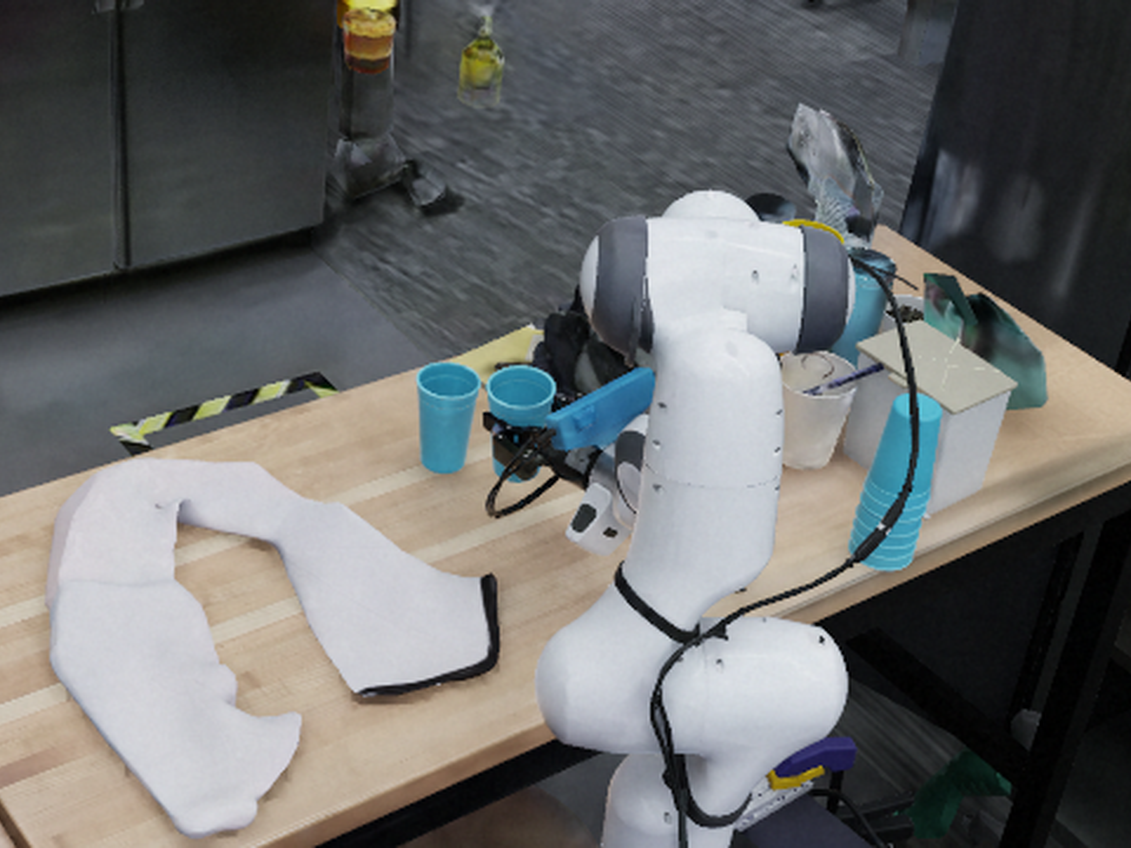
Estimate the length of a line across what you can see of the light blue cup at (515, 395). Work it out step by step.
Physical span ≈ 7.2 cm
Opposite edges: (488, 393), (553, 398)
Span in the image = √((553 − 488)² + (398 − 393)²) = 65 px
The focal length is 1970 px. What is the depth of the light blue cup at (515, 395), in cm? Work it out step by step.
Depth = focal length × physical span ÷ span in the image = 1970 × 7.2 ÷ 65 = 218.2 cm
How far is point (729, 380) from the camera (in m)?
1.473
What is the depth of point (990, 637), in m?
3.324
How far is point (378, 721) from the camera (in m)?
1.958
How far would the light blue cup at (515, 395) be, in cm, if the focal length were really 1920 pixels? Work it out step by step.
Depth = focal length × physical span ÷ span in the image = 1920 × 7.2 ÷ 65 = 212.7 cm
